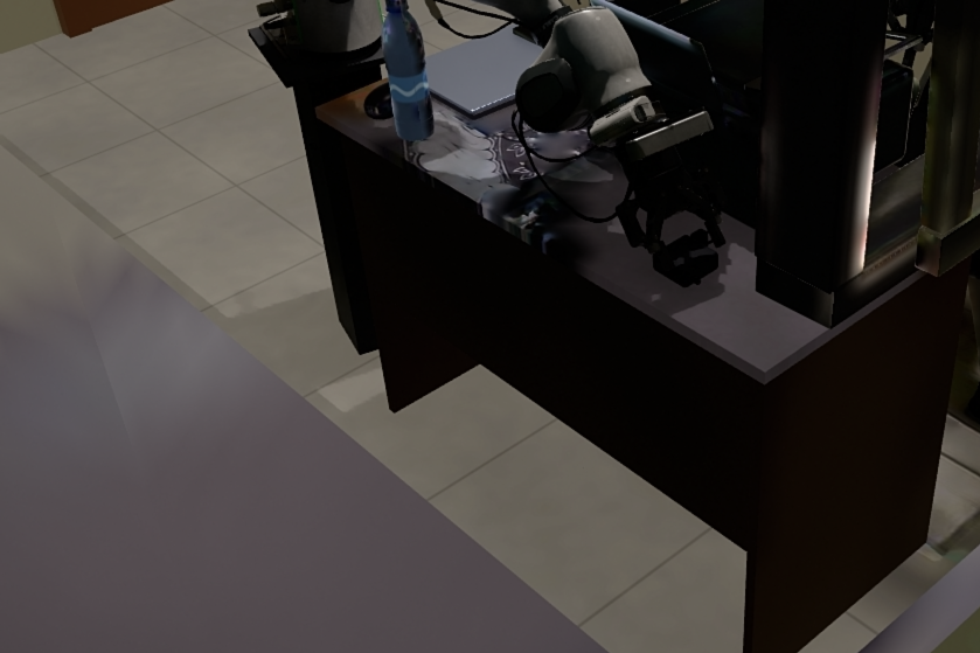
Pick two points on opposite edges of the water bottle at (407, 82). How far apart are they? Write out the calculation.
Real size ≈ 20.8 cm
Edges: (398, 11), (416, 141)
Size in the image = √((416 − 398)² + (141 − 11)²) = 131 px
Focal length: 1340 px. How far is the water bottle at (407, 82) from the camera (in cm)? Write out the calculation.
Depth = focal length × real size ÷ size in the image = 1340 × 20.8 ÷ 131 = 212.8 cm
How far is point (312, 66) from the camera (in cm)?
229.3
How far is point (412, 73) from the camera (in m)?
1.994
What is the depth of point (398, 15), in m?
1.948
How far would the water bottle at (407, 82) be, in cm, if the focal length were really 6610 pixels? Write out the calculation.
Depth = focal length × real size ÷ size in the image = 6610 × 20.8 ÷ 131 = 1049.5 cm
